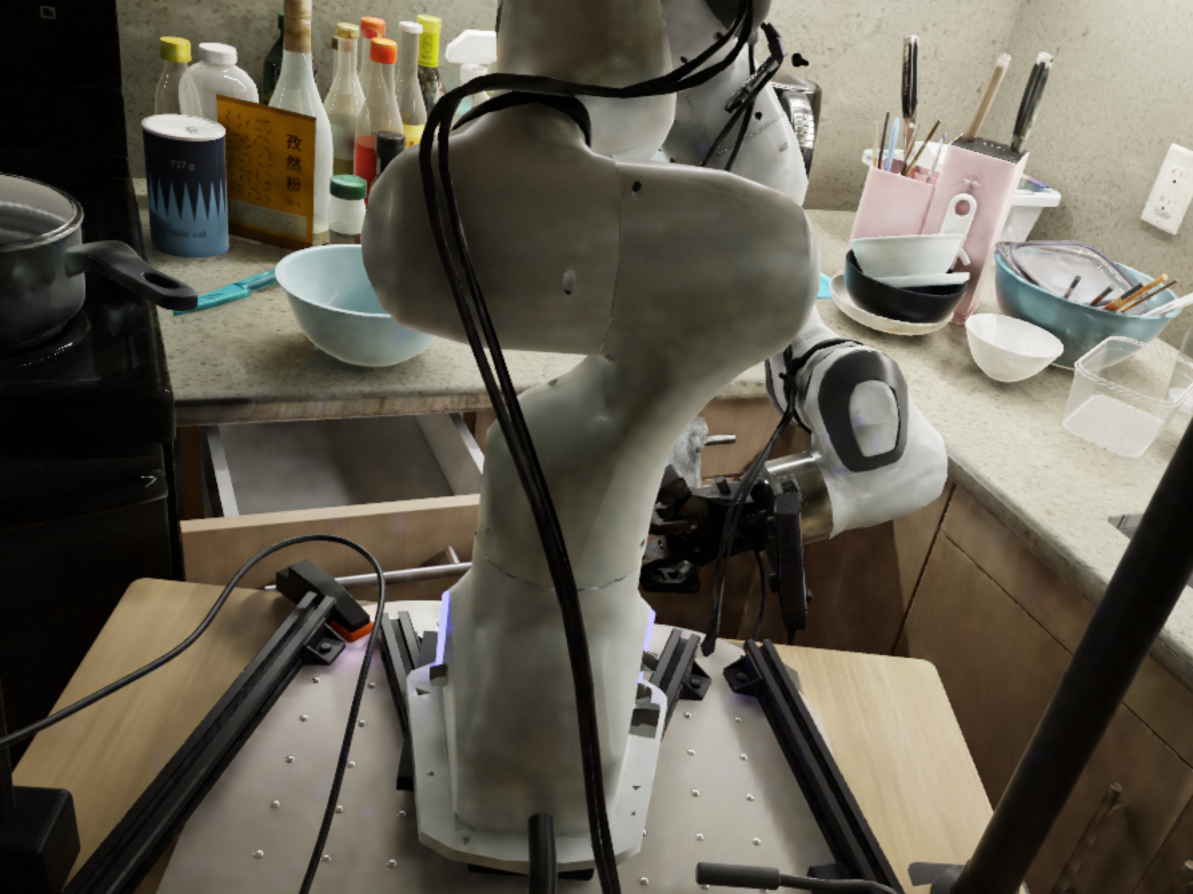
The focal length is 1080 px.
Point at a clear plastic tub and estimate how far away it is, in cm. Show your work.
Position in the image: (1128, 414)
Edge pixels: (1074, 373), (1174, 417)
Size in pixels = √((1174 - 1074)² + (417 - 373)²) = 109 px
True size ≈ 13.7 cm
Depth = focal length · true size / size in pixels = 1080 · 13.7 / 109 = 135.7 cm
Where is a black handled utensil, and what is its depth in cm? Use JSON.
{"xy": [912, 95], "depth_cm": 156.6}
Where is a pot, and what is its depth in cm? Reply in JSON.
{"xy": [28, 299], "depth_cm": 89.4}
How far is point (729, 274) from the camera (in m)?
0.572
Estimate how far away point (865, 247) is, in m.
1.431
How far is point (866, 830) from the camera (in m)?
0.735
